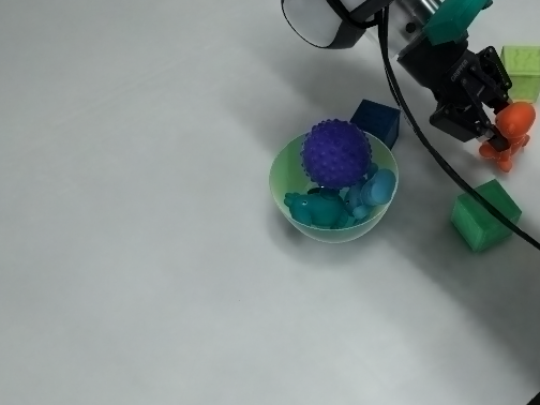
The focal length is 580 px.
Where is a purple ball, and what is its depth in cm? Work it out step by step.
Position in the image: (347, 150)
Endpoints: (335, 118), (335, 190)
Apparent size = 190 - 118 = 72 px
True size ≈ 8.3 cm
Depth = focal length · true size / apparent size = 580 · 8.3 / 72 = 66.9 cm
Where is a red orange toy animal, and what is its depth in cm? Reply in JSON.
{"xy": [508, 120], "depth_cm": 69.1}
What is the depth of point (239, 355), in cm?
67.1
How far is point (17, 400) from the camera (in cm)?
66.8
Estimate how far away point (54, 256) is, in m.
0.762
